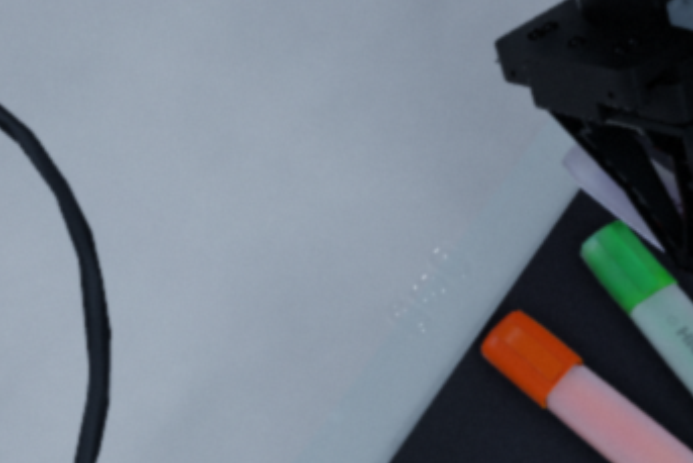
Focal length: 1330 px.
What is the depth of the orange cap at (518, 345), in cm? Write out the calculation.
Physical size: about 3.6 cm
Edges: (495, 326), (559, 380)
Size in pixels = sqrt((559 - 495)^2 + (380 - 326)^2) = 84 px
Distance = focal length * physical size / size in pixels = 1330 * 3.6 / 84 = 57.0 cm
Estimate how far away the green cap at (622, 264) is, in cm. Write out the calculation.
Physical size: about 3.7 cm
Edges: (594, 233), (650, 295)
Size in pixels = sqrt((650 - 594)^2 + (295 - 233)^2) = 84 px
Distance = focal length * physical size / size in pixels = 1330 * 3.7 / 84 = 58.6 cm
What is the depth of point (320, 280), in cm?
62.1
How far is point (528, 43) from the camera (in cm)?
42.6
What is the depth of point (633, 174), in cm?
45.9
